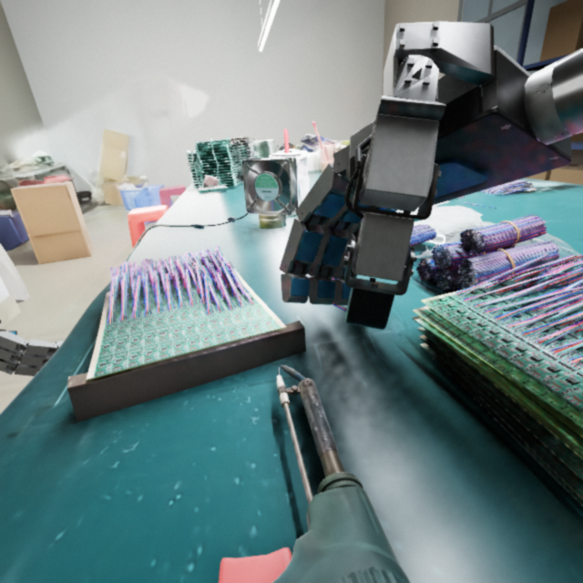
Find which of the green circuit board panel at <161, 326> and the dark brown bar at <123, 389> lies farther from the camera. the green circuit board panel
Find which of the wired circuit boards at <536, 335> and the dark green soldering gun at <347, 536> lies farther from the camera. the wired circuit boards
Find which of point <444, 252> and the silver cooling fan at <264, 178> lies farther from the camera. the silver cooling fan at <264, 178>
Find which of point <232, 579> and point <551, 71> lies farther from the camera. point <551, 71>
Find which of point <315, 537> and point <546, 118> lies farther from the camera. point <546, 118>
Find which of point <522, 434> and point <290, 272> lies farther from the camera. point <290, 272>
